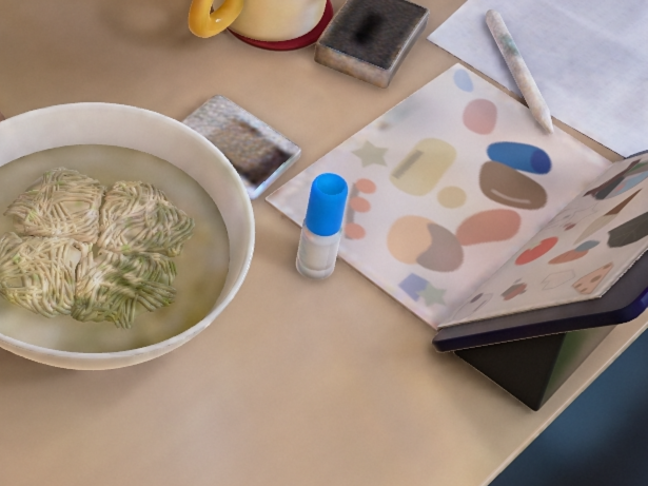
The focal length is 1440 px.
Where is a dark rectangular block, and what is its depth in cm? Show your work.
Position in the image: (355, 51)
Endpoints: (330, 19), (410, 50)
Apparent span = sqrt((410 - 330)^2 + (50 - 19)^2) = 86 px
Physical span ≈ 6.8 cm
Distance = focal length * physical span / apparent span = 1440 * 6.8 / 86 = 113.9 cm
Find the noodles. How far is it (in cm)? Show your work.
Position in the image: (53, 211)
Endpoints: (17, 196), (98, 211)
Apparent span = sqrt((98 - 17)^2 + (211 - 196)^2) = 82 px
Physical span ≈ 5.3 cm
Distance = focal length * physical span / apparent span = 1440 * 5.3 / 82 = 93.1 cm
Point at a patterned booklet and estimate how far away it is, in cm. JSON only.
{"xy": [424, 197], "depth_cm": 104.9}
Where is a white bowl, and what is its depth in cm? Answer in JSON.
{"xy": [209, 191], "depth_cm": 93.3}
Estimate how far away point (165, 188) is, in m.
0.934
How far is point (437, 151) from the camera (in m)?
1.080
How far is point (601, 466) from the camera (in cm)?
181.4
